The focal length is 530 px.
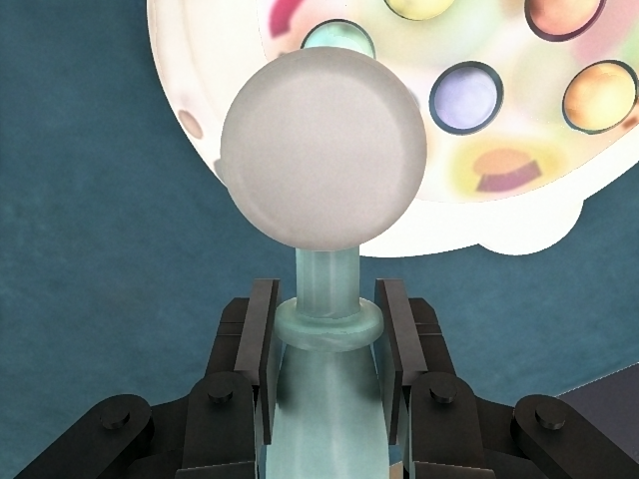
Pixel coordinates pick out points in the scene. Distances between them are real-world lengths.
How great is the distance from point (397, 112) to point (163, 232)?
0.20 m

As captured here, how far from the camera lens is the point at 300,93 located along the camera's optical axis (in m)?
0.08

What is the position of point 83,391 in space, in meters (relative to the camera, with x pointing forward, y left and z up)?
(0.316, 0.141, -0.091)

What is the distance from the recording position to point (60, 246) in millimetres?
267

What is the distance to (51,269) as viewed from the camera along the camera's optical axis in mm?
273

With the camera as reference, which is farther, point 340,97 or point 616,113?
point 616,113

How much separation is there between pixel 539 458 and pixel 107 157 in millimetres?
216

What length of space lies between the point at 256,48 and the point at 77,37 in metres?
0.09

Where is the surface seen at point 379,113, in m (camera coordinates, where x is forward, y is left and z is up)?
(0.081, -0.009, 0.019)

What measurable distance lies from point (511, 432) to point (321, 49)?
75 mm

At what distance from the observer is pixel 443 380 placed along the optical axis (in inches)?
4.02

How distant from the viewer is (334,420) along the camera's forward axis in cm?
12.2

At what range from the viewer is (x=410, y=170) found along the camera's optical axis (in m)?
0.08

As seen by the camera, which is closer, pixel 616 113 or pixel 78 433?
pixel 78 433

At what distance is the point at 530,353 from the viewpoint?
0.30 metres

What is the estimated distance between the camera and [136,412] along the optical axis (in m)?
0.10

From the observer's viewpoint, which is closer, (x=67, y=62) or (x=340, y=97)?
(x=340, y=97)

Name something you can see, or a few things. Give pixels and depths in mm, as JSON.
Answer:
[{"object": "mint green toy hammer", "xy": [320, 122], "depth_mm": 82}]
